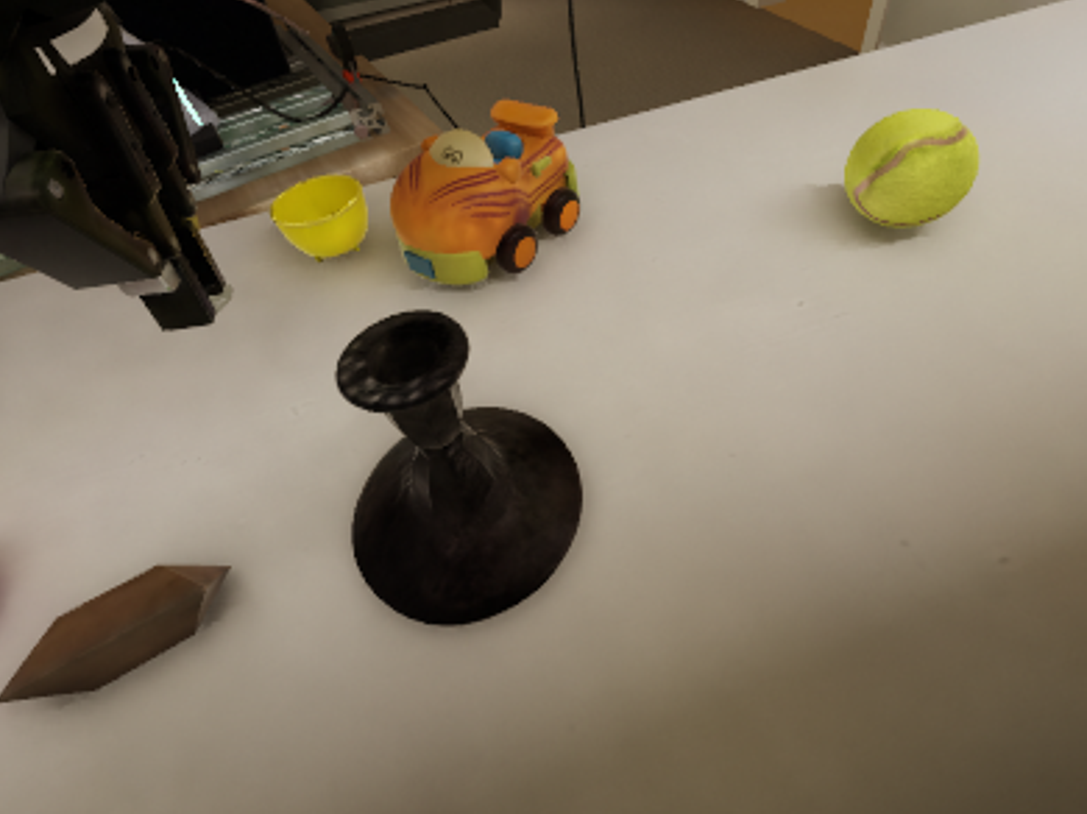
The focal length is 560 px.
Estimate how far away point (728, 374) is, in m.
0.264
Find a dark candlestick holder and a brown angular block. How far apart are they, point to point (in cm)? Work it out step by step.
Dark candlestick holder: pixel (455, 550), depth ≈ 20.5 cm
Brown angular block: pixel (87, 664), depth ≈ 18.8 cm
Difference across the image ≈ 12.5 cm
Depth difference = 20.5 - 18.8 = 1.7 cm
Straight-line distance = √(difference across the image² + depth difference²) = √(12.5² + 1.7²) = 12.6 cm
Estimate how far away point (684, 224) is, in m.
0.352
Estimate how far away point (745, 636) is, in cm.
18.6
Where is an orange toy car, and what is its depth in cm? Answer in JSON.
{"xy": [438, 199], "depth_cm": 30.4}
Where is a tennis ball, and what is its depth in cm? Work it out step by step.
Position in the image: (893, 168)
Edges: (911, 109), (911, 225)
Size in pixels = 225 - 109 = 116 px
Physical size ≈ 6.0 cm
Distance from the camera = focal length · physical size / size in pixels = 560 · 6.0 / 116 = 29.0 cm
